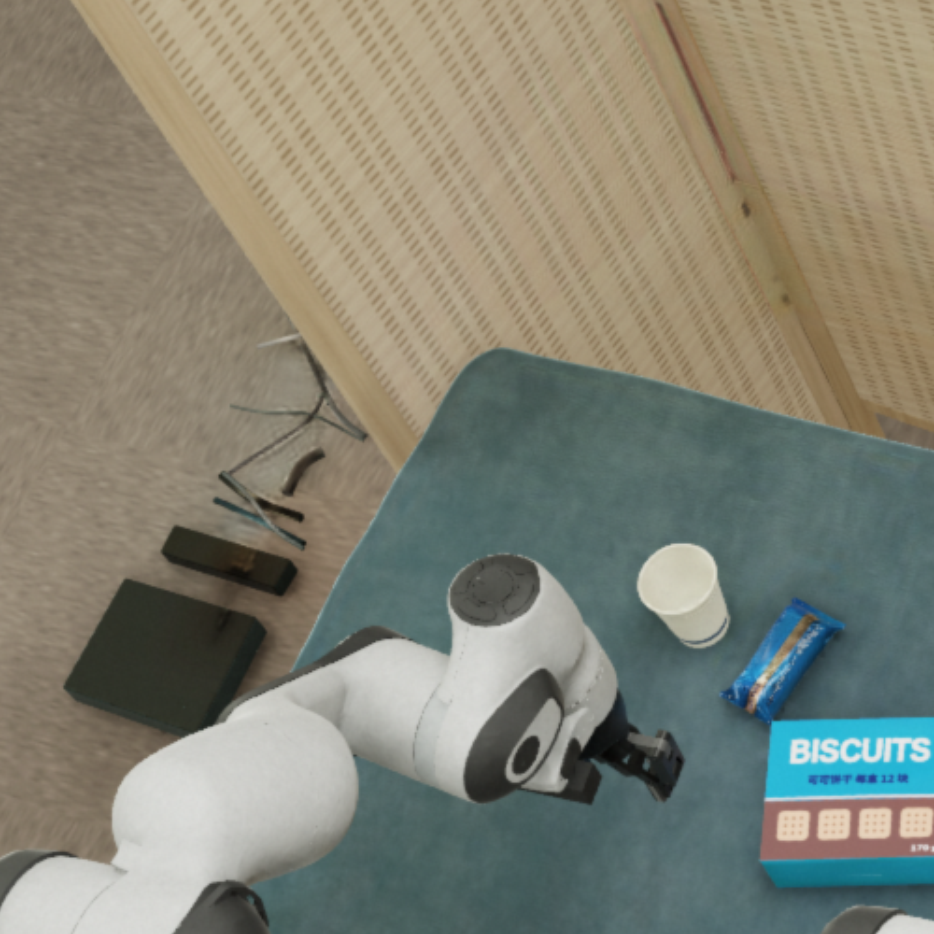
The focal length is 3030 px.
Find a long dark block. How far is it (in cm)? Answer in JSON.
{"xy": [240, 566], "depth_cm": 380.5}
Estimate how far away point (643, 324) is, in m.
3.221
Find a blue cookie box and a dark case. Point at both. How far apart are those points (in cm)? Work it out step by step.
Blue cookie box: at (903, 772), depth: about 259.7 cm
Dark case: at (189, 679), depth: about 372.7 cm
Gap in the image plane: about 86.1 cm
Depth gap = 372.7 - 259.7 = 113.0 cm
Total distance = sqrt(gap in the image plane^2 + depth gap^2) = sqrt(86.1^2 + 113.0^2) = 142.1 cm
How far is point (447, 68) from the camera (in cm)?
277.2
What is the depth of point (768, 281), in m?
3.377
